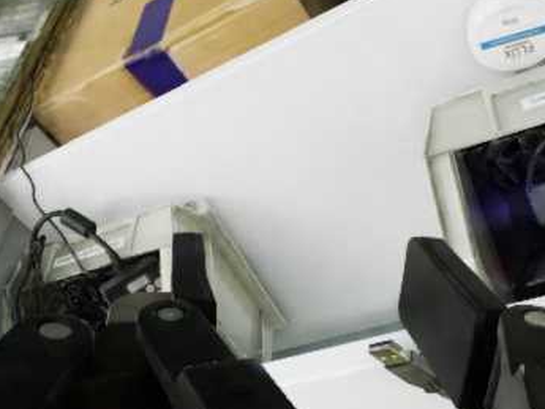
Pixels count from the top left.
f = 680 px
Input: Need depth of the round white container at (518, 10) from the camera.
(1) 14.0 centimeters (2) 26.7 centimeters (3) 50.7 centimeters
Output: 3
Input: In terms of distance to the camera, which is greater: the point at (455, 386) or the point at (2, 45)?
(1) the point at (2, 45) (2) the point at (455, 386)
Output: 1
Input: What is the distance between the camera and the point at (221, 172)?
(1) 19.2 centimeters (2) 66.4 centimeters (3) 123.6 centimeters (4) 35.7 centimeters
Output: 2
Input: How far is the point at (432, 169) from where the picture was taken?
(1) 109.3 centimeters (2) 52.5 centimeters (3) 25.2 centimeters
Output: 2
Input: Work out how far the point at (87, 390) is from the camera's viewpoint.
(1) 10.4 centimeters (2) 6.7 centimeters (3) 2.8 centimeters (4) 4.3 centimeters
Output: 1
